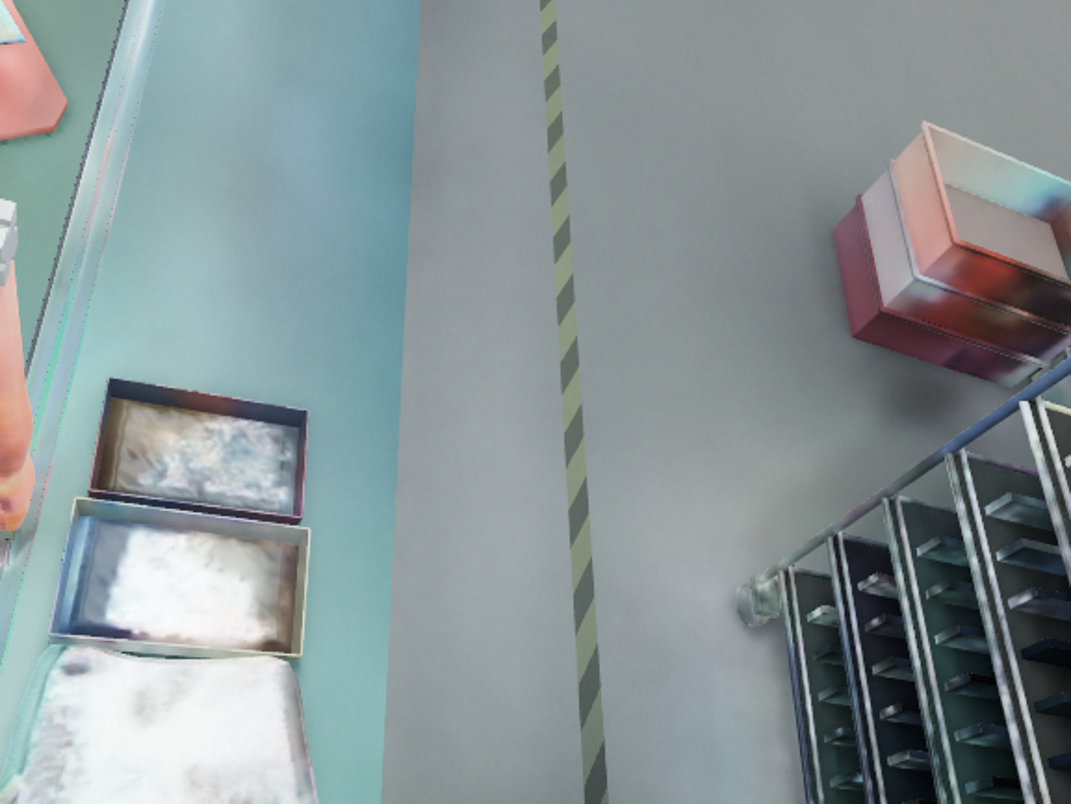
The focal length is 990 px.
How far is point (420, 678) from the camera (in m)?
1.847
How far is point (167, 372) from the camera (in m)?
1.140
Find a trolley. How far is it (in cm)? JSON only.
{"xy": [938, 751], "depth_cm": 159.8}
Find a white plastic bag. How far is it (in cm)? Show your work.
Pixel: (117, 756)
Opposite edges: (5, 760), (313, 771)
Size in the image = √((313 - 5)² + (771 - 760)²) = 308 px
True size ≈ 27.1 cm
Distance from the camera = focal length × true size / size in the image = 990 × 27.1 / 308 = 87.1 cm
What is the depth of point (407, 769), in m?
1.759
